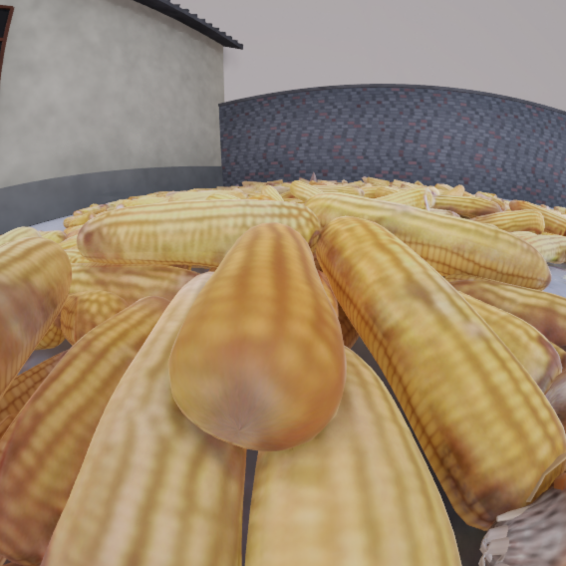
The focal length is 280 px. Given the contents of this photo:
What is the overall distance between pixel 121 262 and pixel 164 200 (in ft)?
1.63

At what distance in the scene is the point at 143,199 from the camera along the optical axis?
65.4 centimetres

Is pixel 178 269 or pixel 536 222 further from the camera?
pixel 536 222

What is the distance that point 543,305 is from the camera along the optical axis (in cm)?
11.4

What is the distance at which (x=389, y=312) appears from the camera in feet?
0.34

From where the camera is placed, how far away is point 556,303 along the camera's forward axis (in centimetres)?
10.9

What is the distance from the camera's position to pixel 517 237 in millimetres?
148

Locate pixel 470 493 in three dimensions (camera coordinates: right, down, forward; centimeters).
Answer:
(5.3, 5.9, 5.1)

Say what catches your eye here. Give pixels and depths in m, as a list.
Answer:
- orange ear (281, 334): 0.053 m
- long ear (437, 376): 0.076 m

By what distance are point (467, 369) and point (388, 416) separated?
0.03 metres

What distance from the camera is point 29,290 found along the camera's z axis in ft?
0.23

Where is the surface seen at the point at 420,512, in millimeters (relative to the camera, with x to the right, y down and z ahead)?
(28, 46, 39)

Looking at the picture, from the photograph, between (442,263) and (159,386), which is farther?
(442,263)

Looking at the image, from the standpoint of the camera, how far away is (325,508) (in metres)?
0.04

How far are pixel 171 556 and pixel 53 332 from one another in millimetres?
175

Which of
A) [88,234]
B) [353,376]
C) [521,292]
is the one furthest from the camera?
[88,234]

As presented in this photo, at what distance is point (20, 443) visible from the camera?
0.05 m

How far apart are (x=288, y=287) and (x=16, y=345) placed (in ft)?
0.27
